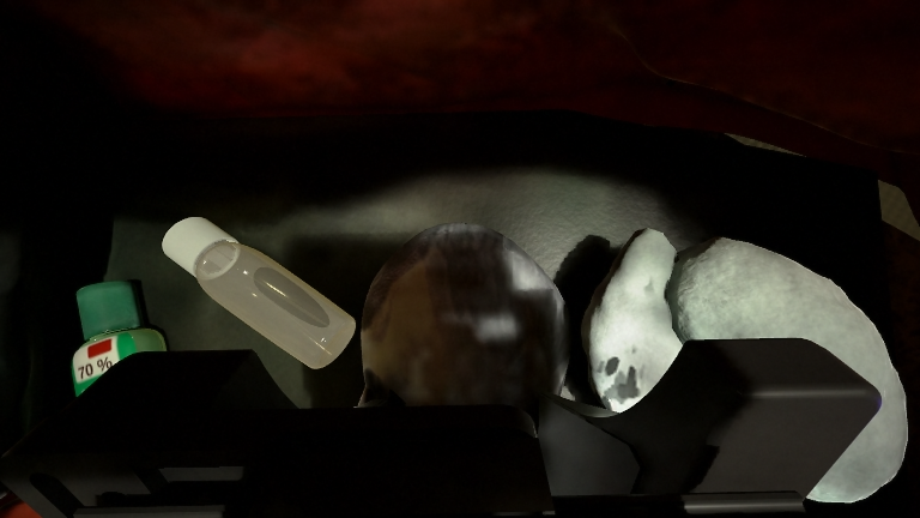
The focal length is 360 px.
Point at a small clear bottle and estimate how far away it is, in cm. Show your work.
Position in the image: (246, 294)
Edge pixels: (203, 251), (342, 350)
Span in the image = √((342 - 203)² + (350 - 251)²) = 171 px
Real span ≈ 7.6 cm
Distance from the camera = focal length · real span / span in the image = 360 · 7.6 / 171 = 16.0 cm
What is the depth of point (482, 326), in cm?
13.0
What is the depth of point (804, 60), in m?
0.105
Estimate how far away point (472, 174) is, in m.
0.181
